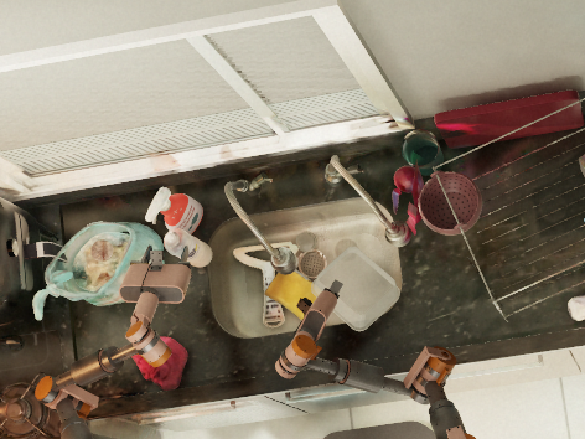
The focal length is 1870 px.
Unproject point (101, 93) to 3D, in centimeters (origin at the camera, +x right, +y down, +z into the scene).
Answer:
(-39.5, -25.9, 385.7)

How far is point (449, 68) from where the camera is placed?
12.942ft

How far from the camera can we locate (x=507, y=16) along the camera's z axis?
363.2cm

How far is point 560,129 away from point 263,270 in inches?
31.86

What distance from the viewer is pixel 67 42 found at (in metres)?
3.450

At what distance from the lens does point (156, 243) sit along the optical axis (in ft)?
14.714

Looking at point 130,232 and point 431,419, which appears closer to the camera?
point 431,419

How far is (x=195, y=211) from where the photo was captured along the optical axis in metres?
4.443

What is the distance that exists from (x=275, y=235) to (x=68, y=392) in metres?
0.724

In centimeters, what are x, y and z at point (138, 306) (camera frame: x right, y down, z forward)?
(-33.4, 18.9, 404.4)

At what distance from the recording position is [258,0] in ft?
10.986

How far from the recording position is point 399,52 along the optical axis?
12.406 feet

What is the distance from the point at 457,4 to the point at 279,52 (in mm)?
403

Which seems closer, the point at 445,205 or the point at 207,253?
the point at 445,205

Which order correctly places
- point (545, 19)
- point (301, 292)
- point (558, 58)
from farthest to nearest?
1. point (301, 292)
2. point (558, 58)
3. point (545, 19)

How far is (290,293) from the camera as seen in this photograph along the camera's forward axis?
4571 millimetres

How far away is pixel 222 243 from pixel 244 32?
1102 millimetres

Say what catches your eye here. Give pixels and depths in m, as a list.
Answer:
- translucent plastic container (358, 289): 4.295 m
